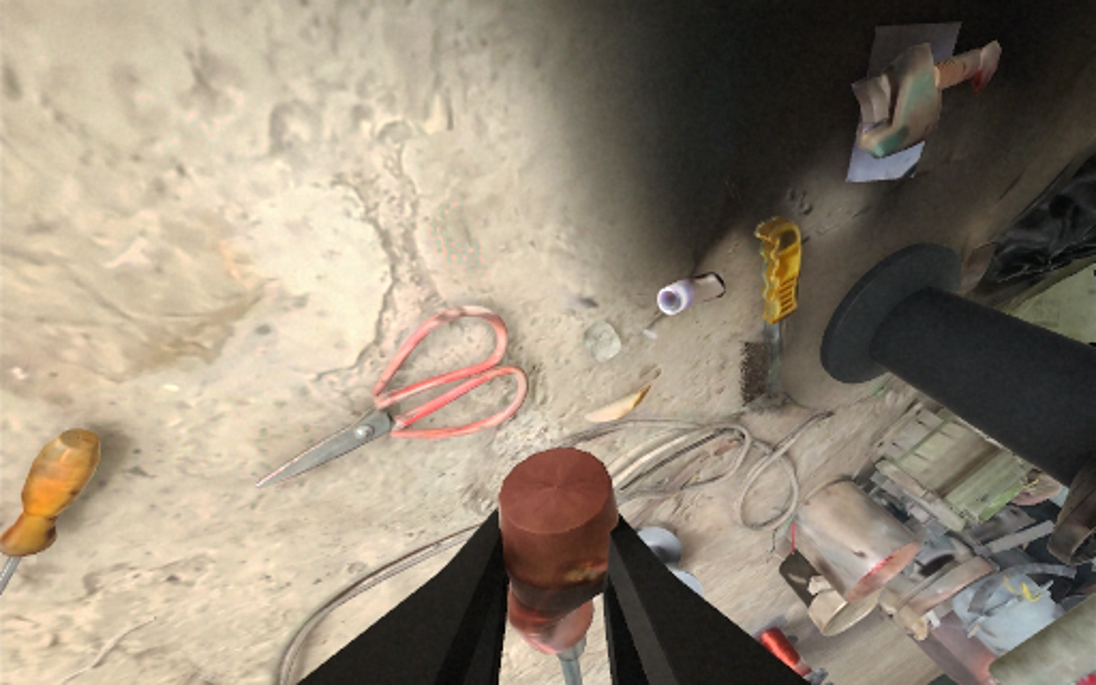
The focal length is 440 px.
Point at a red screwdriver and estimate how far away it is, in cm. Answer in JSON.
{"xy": [551, 555], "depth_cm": 8.4}
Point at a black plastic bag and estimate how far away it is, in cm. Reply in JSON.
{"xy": [1052, 251], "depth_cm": 44.2}
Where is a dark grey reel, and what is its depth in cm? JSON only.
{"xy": [1041, 371], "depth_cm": 32.6}
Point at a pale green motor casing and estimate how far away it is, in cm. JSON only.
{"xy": [962, 484], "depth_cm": 51.3}
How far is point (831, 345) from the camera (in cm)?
43.9
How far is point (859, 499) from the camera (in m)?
0.553
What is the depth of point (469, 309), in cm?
28.5
